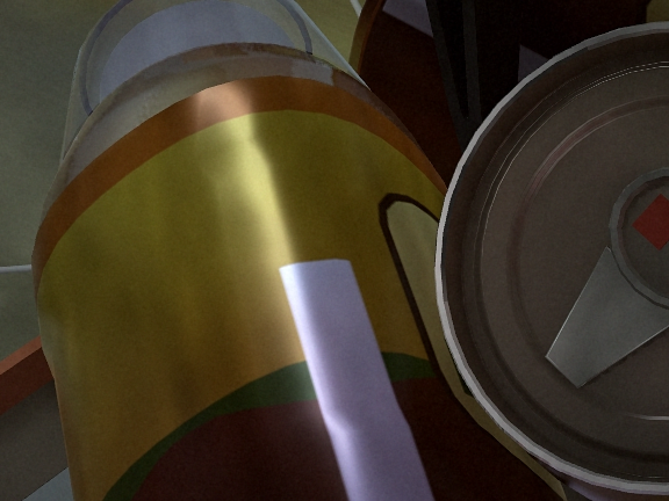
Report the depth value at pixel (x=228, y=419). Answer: Somewhere near 296 millimetres.
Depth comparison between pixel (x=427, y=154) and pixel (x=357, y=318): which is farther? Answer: It would be pixel (x=427, y=154).
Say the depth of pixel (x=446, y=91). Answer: 383 millimetres or so.
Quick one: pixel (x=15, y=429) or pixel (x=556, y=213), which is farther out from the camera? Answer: The farther one is pixel (x=15, y=429).
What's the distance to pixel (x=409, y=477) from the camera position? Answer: It's about 279 millimetres away.
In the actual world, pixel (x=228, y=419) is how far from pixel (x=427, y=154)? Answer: Just about 126 millimetres.
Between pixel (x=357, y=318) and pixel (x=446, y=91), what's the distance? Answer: Roughly 88 millimetres in a straight line.
